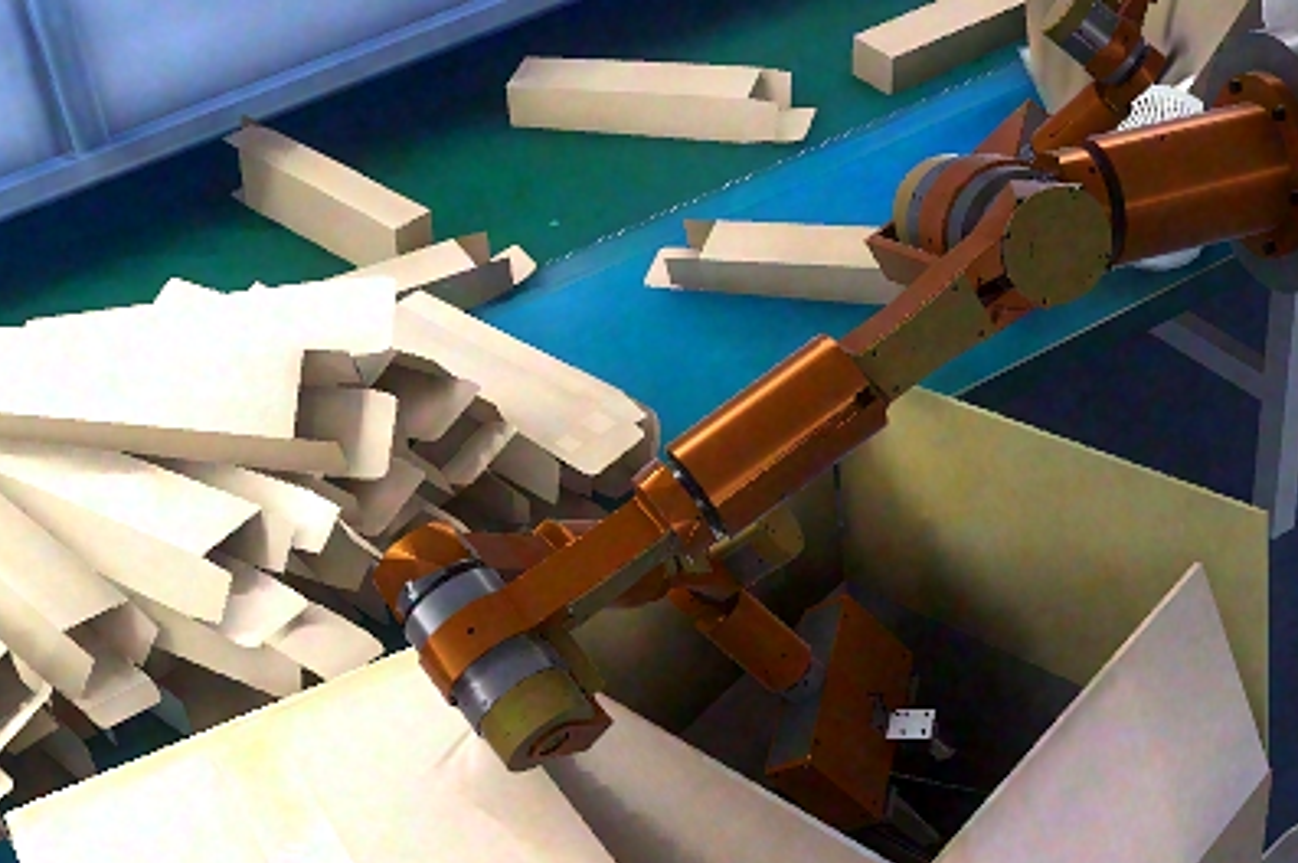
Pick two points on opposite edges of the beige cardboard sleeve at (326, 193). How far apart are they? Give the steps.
True span: about 8.4 cm
Endpoints: (304, 237), (343, 163)
Span in pixels = sqrt((343 - 304)^2 + (237 - 163)^2) = 84 px
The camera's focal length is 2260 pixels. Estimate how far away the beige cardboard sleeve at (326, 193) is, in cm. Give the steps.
Depth = focal length * true span / span in pixels = 2260 * 8.4 / 84 = 226.0 cm
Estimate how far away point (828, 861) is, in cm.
139.0
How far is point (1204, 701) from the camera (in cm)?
159.4
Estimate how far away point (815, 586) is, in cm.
184.2
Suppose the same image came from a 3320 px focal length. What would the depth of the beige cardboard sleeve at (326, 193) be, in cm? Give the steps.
Depth = focal length * true span / span in pixels = 3320 * 8.4 / 84 = 332.0 cm
